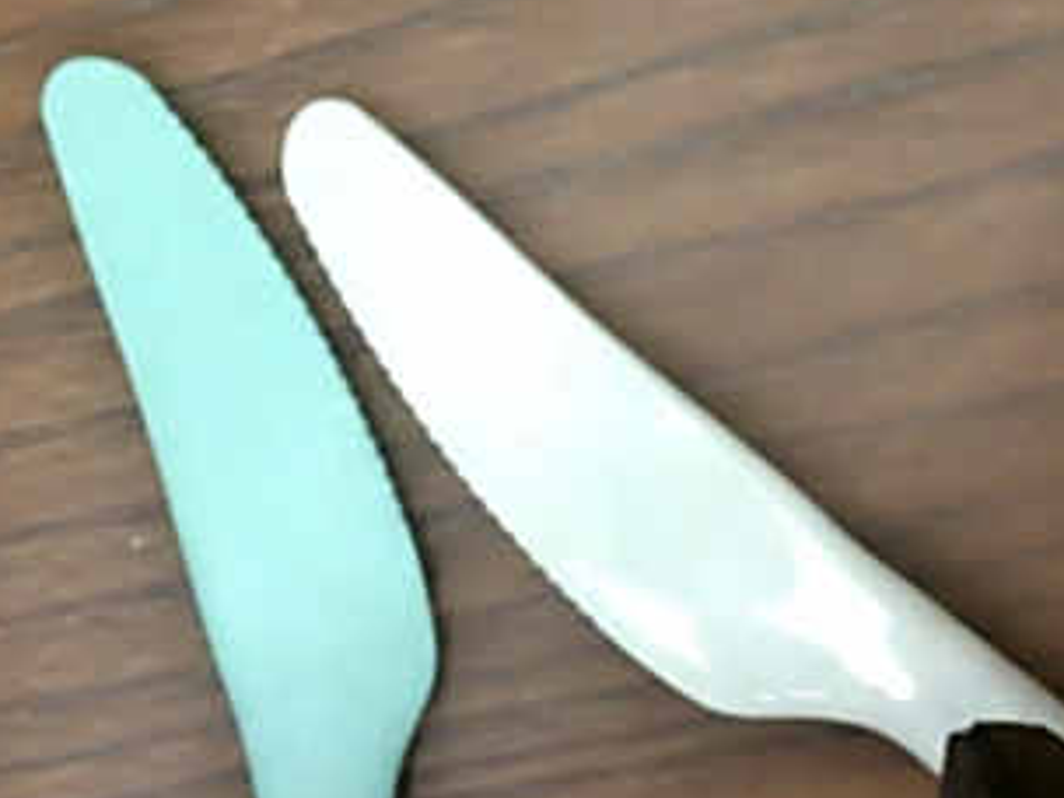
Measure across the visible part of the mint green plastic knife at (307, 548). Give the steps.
Actual size ≈ 2.2 cm
Opposite edges: (192, 583), (402, 521)
Size in pixels = √((402 − 192)² + (583 − 521)²) = 219 px
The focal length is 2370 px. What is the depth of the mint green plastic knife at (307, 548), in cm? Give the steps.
Distance from the camera = focal length × actual size ÷ size in pixels = 2370 × 2.2 ÷ 219 = 23.8 cm
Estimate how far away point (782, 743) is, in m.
0.224
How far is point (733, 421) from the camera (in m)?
0.228
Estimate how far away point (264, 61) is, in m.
0.242
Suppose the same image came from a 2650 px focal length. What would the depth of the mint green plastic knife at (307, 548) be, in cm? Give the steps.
Distance from the camera = focal length × actual size ÷ size in pixels = 2650 × 2.2 ÷ 219 = 26.6 cm
